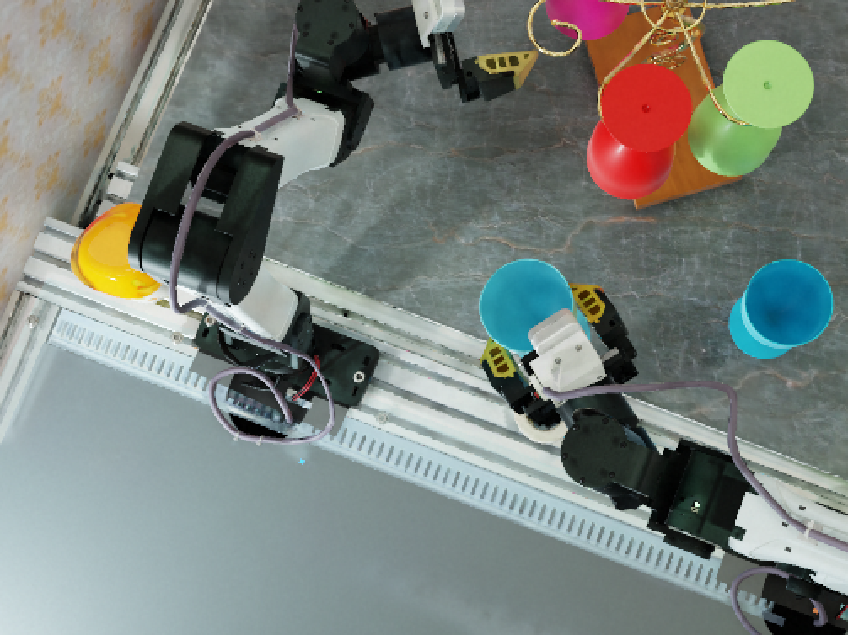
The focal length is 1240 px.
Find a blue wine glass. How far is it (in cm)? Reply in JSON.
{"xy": [779, 317], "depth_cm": 127.5}
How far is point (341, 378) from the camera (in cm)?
135.1
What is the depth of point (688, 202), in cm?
136.3
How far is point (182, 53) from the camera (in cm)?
149.4
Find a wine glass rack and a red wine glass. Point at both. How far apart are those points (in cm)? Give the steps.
Wine glass rack: pixel (676, 21), depth: about 110.1 cm
Red wine glass: pixel (621, 154), depth: about 110.5 cm
Offset in the image plane: about 12.7 cm
Depth offset = 110.5 - 110.1 = 0.4 cm
Straight-line distance = sqrt(offset in the image plane^2 + depth offset^2) = sqrt(12.7^2 + 0.4^2) = 12.7 cm
